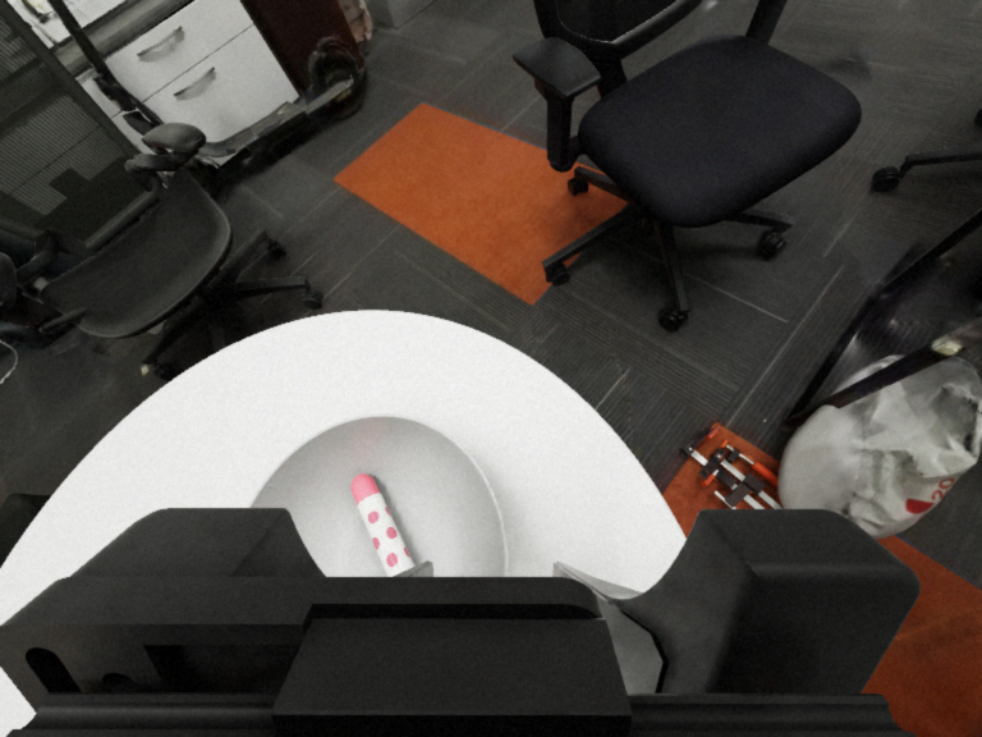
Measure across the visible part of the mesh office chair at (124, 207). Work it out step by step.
True size ≈ 66.2 cm
Edge pixels: (41, 332), (181, 123)
Apparent size = √((181 − 41)² + (332 − 123)²) = 252 px
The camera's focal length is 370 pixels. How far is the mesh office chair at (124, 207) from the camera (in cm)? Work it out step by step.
Depth = focal length × true size ÷ apparent size = 370 × 66.2 ÷ 252 = 97.2 cm
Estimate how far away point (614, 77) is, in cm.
92.6
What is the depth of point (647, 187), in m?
0.736
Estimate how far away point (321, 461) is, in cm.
25.9
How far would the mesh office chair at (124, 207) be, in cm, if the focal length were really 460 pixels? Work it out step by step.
Depth = focal length × true size ÷ apparent size = 460 × 66.2 ÷ 252 = 120.8 cm
